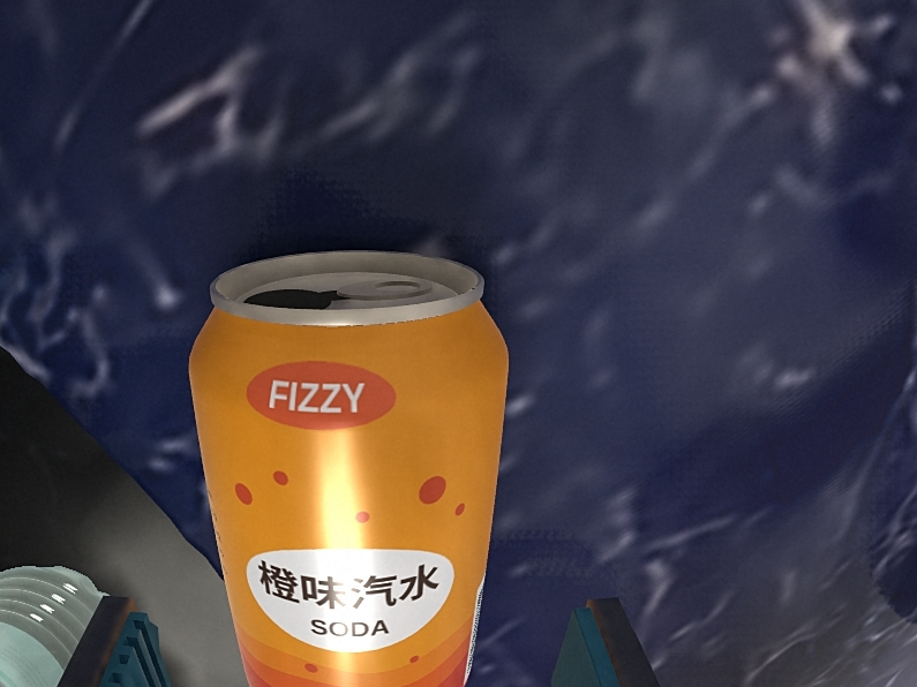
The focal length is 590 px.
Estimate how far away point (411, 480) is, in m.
0.100
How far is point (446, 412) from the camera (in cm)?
9.8
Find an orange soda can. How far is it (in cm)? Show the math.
Pixel: (383, 598)
Opposite edges: (208, 497), (494, 497)
Span in pixels = 494 − 208 = 286 px
Physical span ≈ 5.7 cm
Depth = focal length × physical span ÷ span in pixels = 590 × 5.7 ÷ 286 = 11.8 cm
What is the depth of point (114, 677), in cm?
8.2
